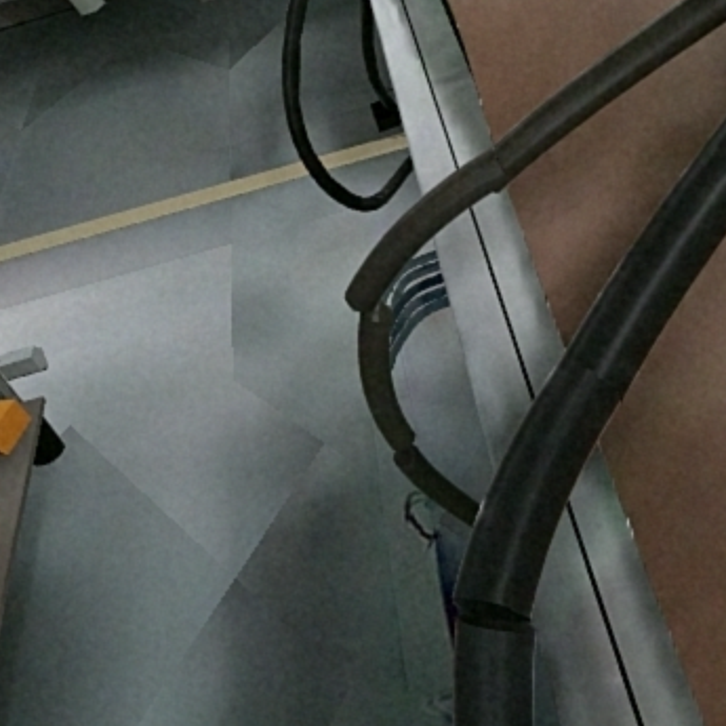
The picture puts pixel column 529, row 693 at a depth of ten centimetres.
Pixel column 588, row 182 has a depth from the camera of eighteen centimetres.
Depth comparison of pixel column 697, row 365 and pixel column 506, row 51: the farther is pixel column 506, row 51.
